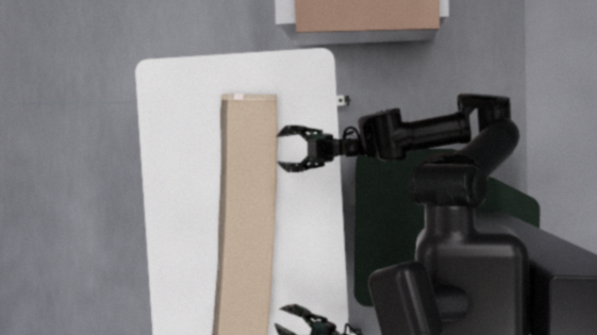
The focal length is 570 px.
Query: Is the long brown strip at (241,201) in front of the spot at pixel (542,113), as seen from the camera? Reply YES or NO.
Result: YES
Query: Taking depth into account, what's the distance between the spot at pixel (542,113) and the long brown strip at (241,201)? Use m. Number only.
Result: 1.40
Query: Now find how far the spot at pixel (71,198) is from the spot at pixel (110,28). Use m. Number only.
Result: 0.78
Query: Tell me how far into the scene the spot at pixel (135,177) sits, measured from the camera. Use m. Number only.
Result: 2.59
Query: Along the viewing direction, how far away is the spot at pixel (596,206)? Use m. Number only.
Result: 2.33
